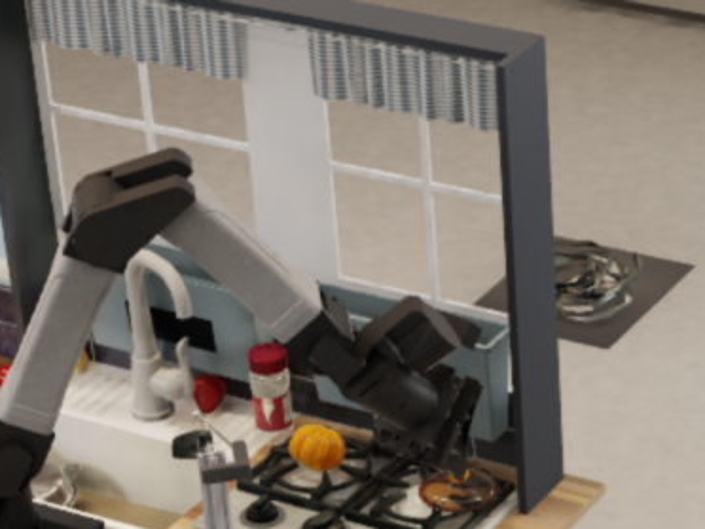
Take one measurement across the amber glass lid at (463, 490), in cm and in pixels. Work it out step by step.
Physical span: about 8.7 cm
Endpoints: (419, 494), (500, 488)
Apparent span = sqrt((500 - 419)^2 + (494 - 488)^2) = 81 px
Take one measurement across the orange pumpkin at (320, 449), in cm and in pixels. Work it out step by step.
Physical span: about 5.9 cm
Endpoints: (293, 436), (341, 460)
Apparent span = sqrt((341 - 293)^2 + (460 - 436)^2) = 54 px
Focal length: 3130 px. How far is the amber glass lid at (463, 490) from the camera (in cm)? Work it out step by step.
Distance from the camera = focal length * physical span / apparent span = 3130 * 8.7 / 81 = 336.2 cm
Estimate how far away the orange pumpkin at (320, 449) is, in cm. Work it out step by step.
Distance from the camera = focal length * physical span / apparent span = 3130 * 5.9 / 54 = 342.0 cm
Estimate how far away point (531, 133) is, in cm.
317.0
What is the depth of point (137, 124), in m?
3.48
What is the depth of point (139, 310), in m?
3.50
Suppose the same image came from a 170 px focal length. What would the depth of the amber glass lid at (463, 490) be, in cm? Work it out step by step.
Distance from the camera = focal length * physical span / apparent span = 170 * 8.7 / 81 = 18.3 cm
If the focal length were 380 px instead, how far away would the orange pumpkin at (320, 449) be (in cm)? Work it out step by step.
Distance from the camera = focal length * physical span / apparent span = 380 * 5.9 / 54 = 41.5 cm
